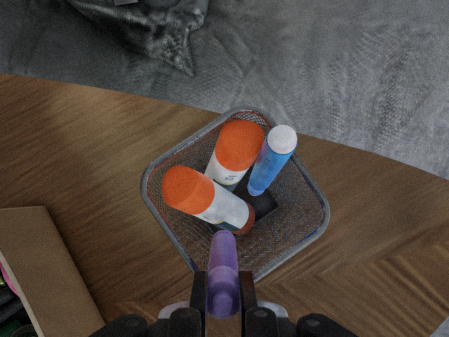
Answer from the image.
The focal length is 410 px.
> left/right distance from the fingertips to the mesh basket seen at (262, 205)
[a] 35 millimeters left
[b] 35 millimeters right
b
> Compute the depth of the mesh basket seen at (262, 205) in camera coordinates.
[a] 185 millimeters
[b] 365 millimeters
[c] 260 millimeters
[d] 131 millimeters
b
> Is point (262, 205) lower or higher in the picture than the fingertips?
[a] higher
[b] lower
a
